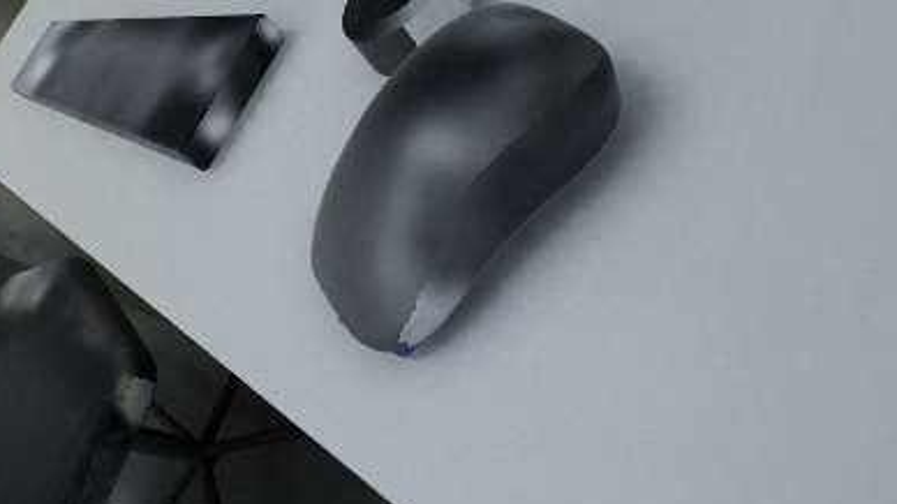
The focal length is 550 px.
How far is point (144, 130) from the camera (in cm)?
28.9
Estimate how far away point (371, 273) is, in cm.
14.9
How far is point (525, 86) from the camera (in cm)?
13.2
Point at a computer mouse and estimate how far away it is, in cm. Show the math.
Pixel: (394, 225)
Endpoints: (326, 296), (575, 27)
Size in pixels = √((575 − 326)² + (296 − 27)²) = 367 px
Physical size ≈ 9.9 cm
Depth = focal length × physical size ÷ size in pixels = 550 × 9.9 ÷ 367 = 14.8 cm
